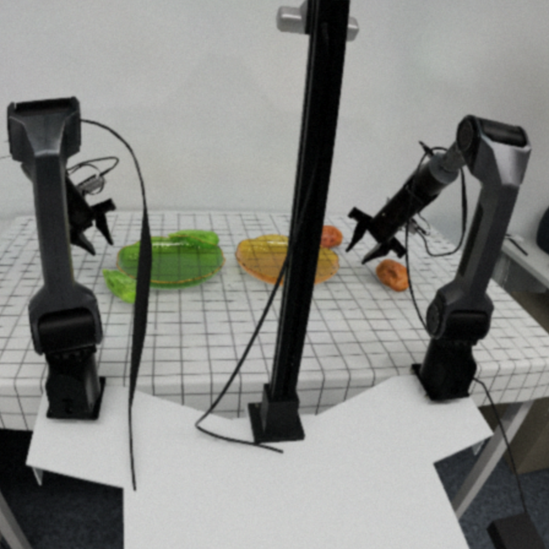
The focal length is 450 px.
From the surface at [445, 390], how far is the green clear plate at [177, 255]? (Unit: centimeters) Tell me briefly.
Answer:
It comes to 69.7cm.
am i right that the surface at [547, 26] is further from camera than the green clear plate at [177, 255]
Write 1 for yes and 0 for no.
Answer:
1
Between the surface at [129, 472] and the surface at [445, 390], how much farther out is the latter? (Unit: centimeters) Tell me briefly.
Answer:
Around 16.1cm, I think.
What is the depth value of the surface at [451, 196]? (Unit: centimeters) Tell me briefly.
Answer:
About 155.0cm from the camera.
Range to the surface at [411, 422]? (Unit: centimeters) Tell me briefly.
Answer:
Looks like 67.0cm.
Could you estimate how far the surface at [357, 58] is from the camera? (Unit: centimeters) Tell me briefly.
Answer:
I'd say 127.1cm.
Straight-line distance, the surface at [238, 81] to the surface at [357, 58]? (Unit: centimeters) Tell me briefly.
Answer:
I'd say 36.8cm.
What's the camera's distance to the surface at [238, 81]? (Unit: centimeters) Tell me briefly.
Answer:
It's roughly 124.6cm from the lens.
